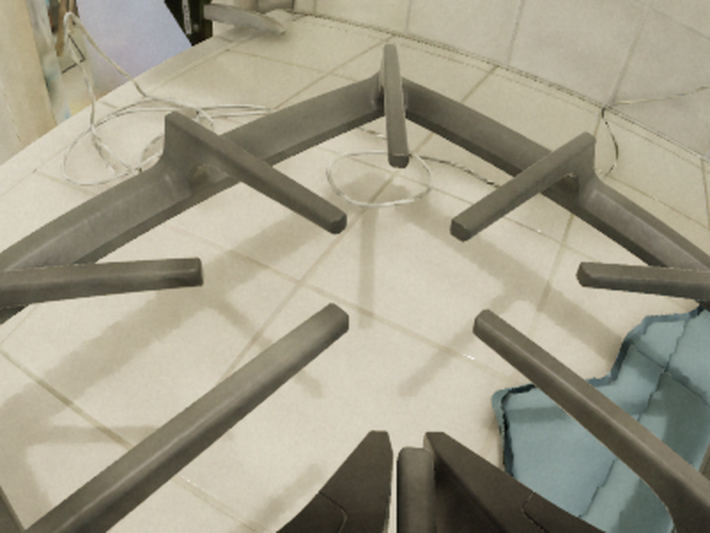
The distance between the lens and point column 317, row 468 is 18.3 cm.
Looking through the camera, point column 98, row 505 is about 7.4 cm away.
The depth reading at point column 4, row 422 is 18.1 cm.
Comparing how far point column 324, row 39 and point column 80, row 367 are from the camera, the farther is point column 324, row 39.
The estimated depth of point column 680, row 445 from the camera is 19.2 cm.
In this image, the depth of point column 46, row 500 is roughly 16.1 cm.
